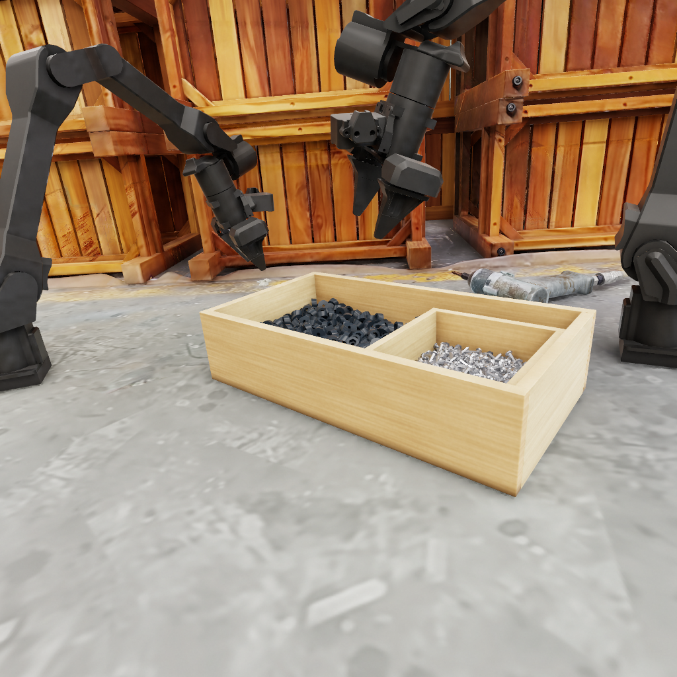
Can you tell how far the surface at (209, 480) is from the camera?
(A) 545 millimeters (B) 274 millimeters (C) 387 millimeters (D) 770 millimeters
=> C
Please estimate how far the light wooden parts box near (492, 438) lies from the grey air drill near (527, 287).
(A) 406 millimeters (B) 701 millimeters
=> A
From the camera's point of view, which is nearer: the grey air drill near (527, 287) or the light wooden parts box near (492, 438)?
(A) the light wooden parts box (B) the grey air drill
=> A
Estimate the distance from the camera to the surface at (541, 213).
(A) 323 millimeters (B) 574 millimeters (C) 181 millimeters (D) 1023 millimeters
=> D
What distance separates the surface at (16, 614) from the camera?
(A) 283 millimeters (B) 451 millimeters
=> A
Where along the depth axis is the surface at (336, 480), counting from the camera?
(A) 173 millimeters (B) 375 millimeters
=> B
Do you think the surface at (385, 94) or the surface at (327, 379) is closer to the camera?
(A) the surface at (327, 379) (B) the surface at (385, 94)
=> A
